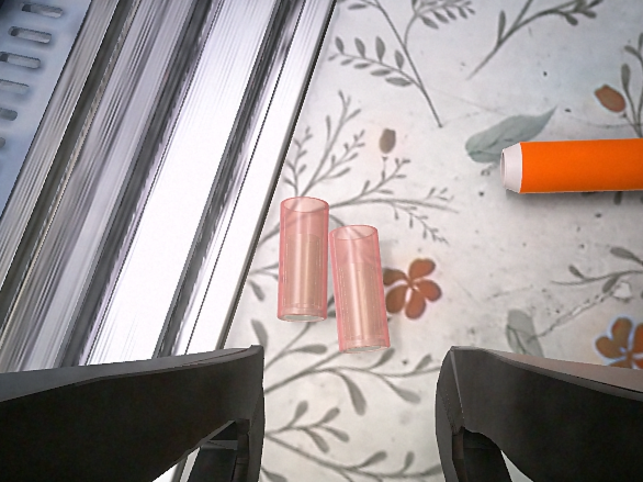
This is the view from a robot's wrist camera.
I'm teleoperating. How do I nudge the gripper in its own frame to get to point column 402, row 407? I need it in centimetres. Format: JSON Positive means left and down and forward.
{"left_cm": -1.5, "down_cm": 4.1, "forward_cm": 6.8}
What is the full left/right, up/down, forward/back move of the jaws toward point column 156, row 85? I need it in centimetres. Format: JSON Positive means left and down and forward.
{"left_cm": 6.8, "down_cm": -4.9, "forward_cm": 13.2}
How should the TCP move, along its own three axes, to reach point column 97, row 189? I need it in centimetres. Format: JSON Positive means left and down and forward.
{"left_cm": 8.6, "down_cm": -1.5, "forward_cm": 11.6}
